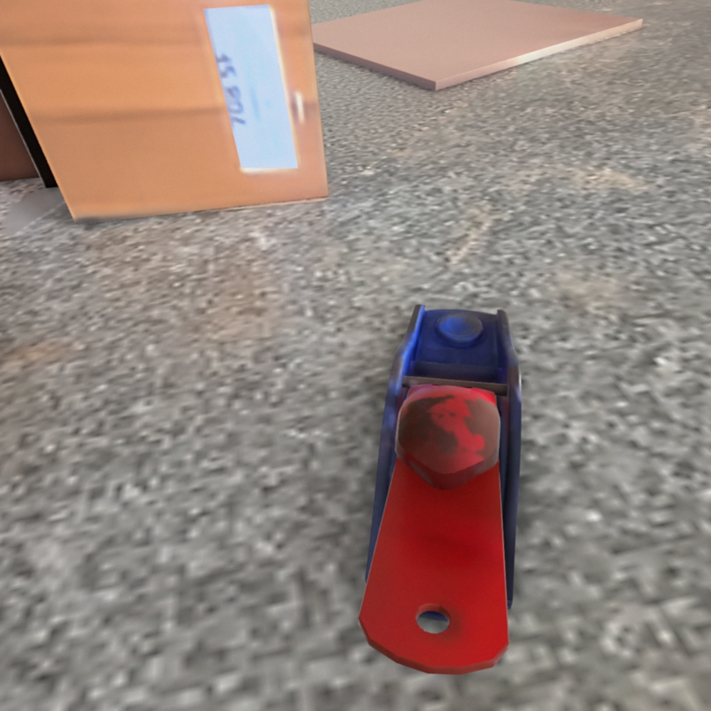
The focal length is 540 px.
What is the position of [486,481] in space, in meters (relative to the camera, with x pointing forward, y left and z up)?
(0.157, -0.038, -0.036)

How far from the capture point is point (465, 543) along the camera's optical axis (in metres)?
0.135

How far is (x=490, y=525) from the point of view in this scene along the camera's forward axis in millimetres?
140

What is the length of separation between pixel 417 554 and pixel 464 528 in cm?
1.6

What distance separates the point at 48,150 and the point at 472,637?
341mm

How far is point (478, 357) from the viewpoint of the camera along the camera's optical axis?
0.735 ft

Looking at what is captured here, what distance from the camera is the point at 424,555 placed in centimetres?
13.1

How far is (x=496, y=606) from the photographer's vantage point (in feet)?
0.385

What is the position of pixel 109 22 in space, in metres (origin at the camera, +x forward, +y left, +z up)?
(0.282, 0.127, 0.172)

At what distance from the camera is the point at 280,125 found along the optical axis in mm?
324

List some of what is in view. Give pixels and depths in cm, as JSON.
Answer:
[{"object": "red plane iron", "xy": [424, 527], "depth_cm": 14.0}, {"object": "flat square board", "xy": [454, 45], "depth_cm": 60.8}]

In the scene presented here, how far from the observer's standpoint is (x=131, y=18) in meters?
0.282

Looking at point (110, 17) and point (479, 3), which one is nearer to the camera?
point (110, 17)

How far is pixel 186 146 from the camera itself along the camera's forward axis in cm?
32.6

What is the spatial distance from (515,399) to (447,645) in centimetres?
8.8

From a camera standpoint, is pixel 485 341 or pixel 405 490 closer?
pixel 405 490

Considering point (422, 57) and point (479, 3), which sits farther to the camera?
point (479, 3)

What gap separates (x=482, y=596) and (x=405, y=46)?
64.6 centimetres
